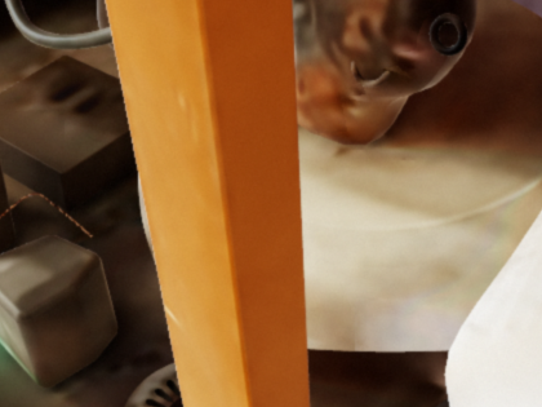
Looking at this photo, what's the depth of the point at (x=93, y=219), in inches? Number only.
33.4
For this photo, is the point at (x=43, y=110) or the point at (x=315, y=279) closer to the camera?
point at (x=315, y=279)
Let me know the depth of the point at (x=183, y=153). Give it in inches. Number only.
14.9
